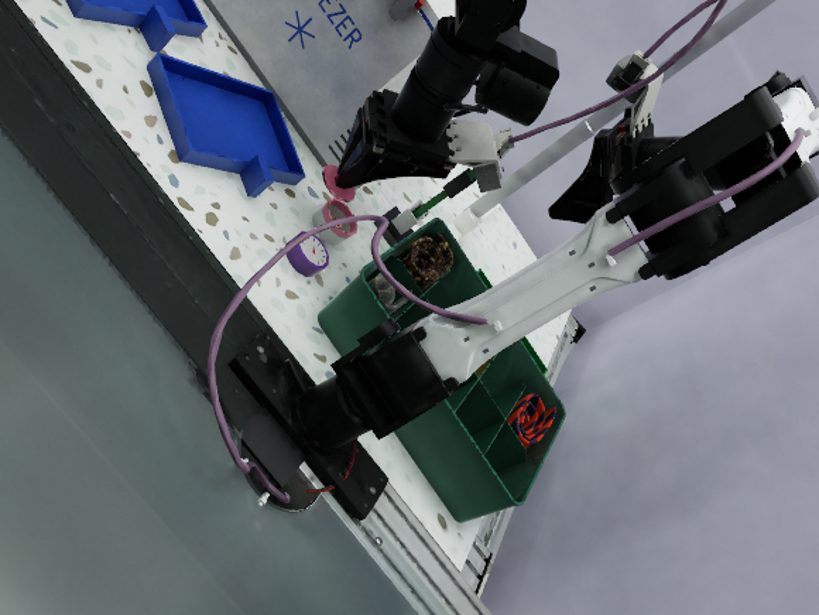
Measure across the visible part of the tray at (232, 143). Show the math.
Real span: about 15.0 cm
Edge pixels: (204, 68), (253, 197)
Span in the image = sqrt((253 - 204)^2 + (197 - 68)^2) = 138 px
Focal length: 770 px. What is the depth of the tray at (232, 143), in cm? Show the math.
Depth = focal length * real span / span in the image = 770 * 15.0 / 138 = 83.7 cm
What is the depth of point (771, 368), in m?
0.910
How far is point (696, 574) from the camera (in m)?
0.699
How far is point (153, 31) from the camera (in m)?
0.792
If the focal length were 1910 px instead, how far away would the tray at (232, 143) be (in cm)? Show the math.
Depth = focal length * real span / span in the image = 1910 * 15.0 / 138 = 207.6 cm
